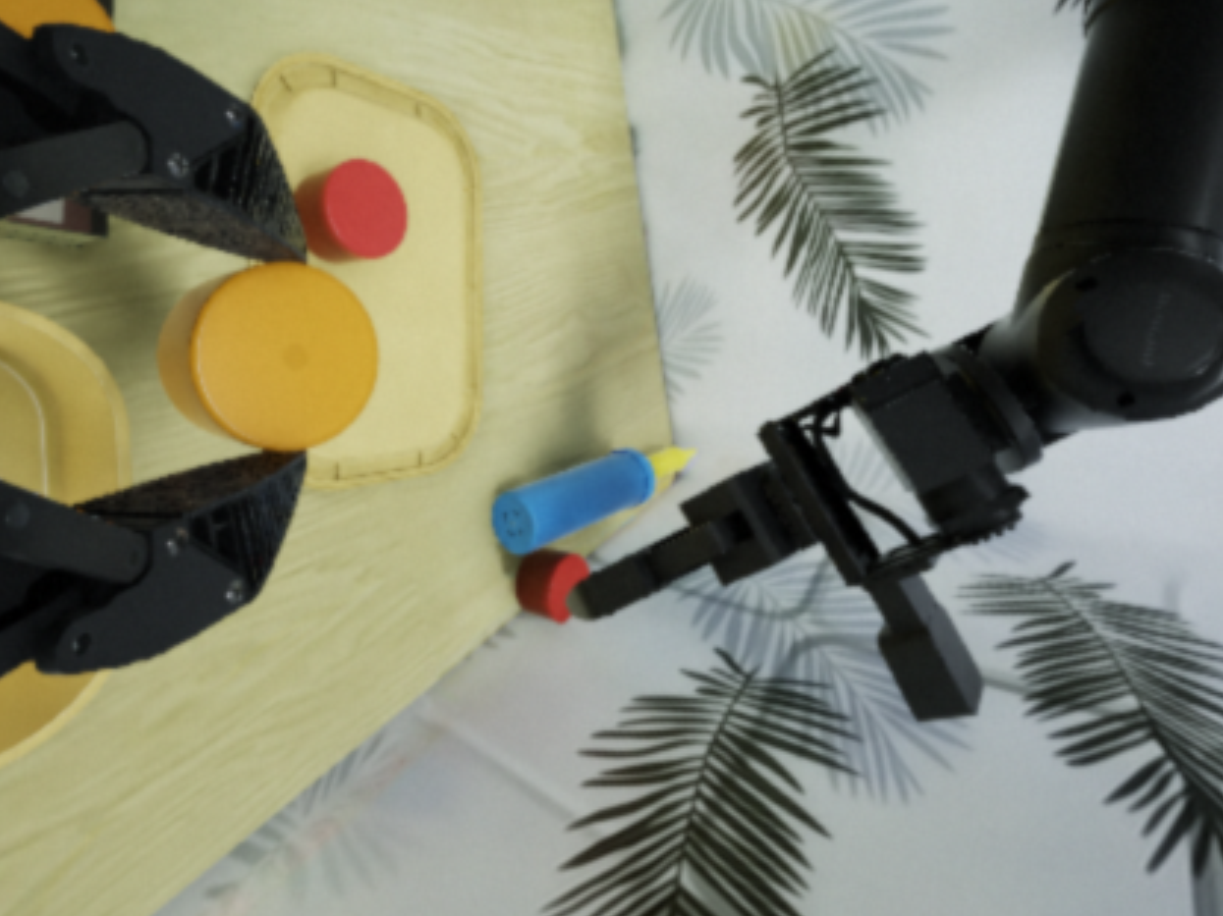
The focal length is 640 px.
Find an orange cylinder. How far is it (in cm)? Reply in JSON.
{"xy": [310, 375], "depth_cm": 18.6}
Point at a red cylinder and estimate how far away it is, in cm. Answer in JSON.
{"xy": [349, 192], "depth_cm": 34.5}
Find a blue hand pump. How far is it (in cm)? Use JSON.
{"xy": [608, 478], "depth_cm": 53.3}
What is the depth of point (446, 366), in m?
0.45
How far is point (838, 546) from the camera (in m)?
0.35
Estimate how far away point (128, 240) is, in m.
0.30
